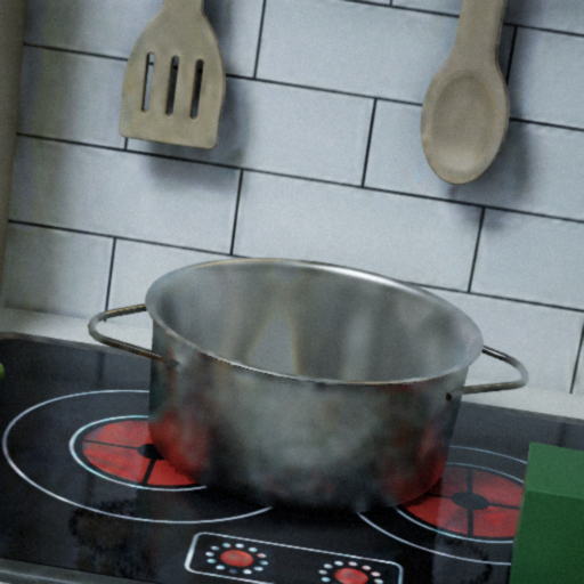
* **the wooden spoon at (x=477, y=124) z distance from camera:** 72.7 cm.
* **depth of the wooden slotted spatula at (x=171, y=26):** 72.3 cm.
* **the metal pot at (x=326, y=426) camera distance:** 61.8 cm.
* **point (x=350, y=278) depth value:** 71.8 cm.
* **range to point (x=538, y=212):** 75.8 cm.
